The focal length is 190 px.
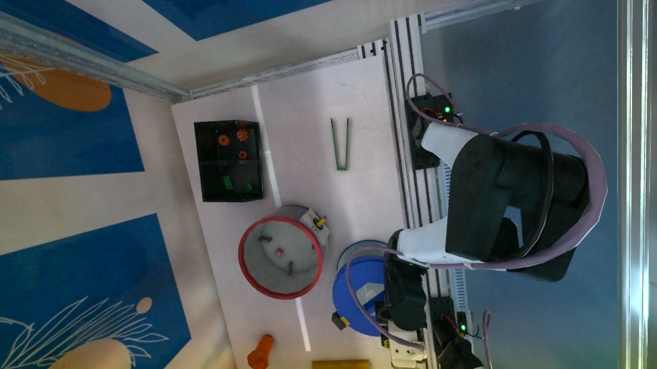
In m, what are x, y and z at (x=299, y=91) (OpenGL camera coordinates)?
(-0.089, 0.284, -0.583)

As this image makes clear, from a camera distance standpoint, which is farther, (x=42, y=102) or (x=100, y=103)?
(x=100, y=103)

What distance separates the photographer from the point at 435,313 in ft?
1.97

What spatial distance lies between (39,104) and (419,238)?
764 millimetres

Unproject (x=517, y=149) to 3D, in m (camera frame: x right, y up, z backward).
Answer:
(0.169, 0.031, -0.172)

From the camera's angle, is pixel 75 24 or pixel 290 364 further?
pixel 290 364

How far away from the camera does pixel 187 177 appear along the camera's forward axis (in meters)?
0.69

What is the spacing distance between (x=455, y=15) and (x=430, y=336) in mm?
951

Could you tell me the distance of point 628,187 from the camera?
0.51m

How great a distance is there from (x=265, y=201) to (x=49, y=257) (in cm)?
43.4

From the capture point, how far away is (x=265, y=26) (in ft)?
1.55

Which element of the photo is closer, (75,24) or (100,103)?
(75,24)

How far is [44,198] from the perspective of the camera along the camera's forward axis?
0.37 meters

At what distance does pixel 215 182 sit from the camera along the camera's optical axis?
2.086 ft

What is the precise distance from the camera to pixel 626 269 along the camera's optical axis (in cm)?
53.4

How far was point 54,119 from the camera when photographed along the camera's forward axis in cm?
39.7

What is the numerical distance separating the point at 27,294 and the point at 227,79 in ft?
2.26
